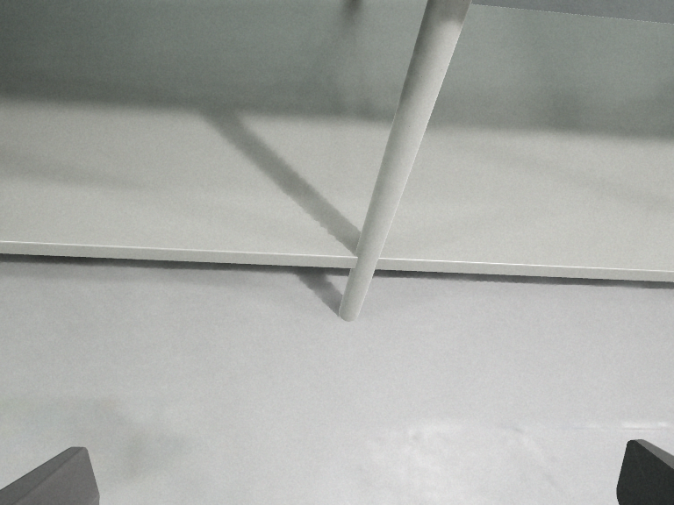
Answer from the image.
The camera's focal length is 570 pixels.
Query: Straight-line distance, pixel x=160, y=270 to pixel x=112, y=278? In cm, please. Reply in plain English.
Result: It comes to 8.5 cm.
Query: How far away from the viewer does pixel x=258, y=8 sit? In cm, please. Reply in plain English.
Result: Pixel x=258, y=8 sits about 115.6 cm away.
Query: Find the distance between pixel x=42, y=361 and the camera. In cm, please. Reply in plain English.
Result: I'd estimate 95.1 cm.
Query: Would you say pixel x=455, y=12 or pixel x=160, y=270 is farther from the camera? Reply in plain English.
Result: Pixel x=160, y=270 lies farther out.
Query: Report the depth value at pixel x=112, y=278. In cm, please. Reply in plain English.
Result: I'd say 104.5 cm.
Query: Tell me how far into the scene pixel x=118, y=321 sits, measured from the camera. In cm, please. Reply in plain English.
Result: Roughly 100.4 cm from the viewpoint.
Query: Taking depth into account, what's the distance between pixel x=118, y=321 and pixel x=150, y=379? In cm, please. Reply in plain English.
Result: Roughly 12.6 cm.
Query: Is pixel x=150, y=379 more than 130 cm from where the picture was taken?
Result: no
